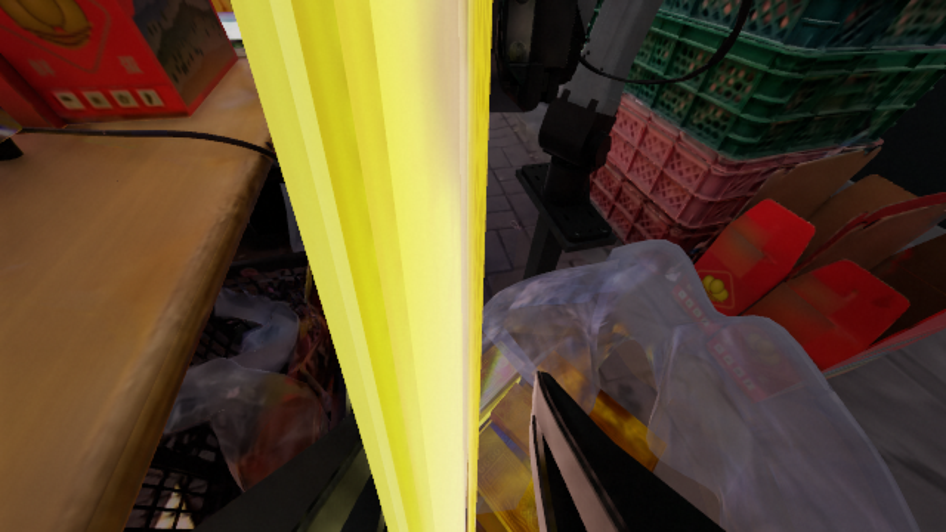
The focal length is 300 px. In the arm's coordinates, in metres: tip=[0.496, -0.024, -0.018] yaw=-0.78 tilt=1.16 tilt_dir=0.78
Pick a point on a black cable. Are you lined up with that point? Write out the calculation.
Black cable: at (141, 135)
Going straight down, the gripper lands at: (466, 430)
Offset right in the picture ≈ -0.348 m
Offset up in the picture ≈ 0.272 m
Picture right, in the arm's axes = (cos(yaw), sin(yaw)) = (cos(-0.78), sin(-0.78)) = (0.711, -0.703)
Picture up, in the arm's axes = (-sin(yaw), cos(yaw)) = (0.703, 0.711)
Move = offset right · picture right + offset up · picture up = -0.348 · (0.711, -0.703) + 0.272 · (0.703, 0.711) = (-0.056, 0.438) m
New position = tip + move = (0.496, -0.024) + (-0.056, 0.438) = (0.440, 0.414) m
Length of the move = √((-0.056)² + 0.438²) = 0.442 m
Lined up (within 0.02 m)? 0.442 ≥ 0.02, so no
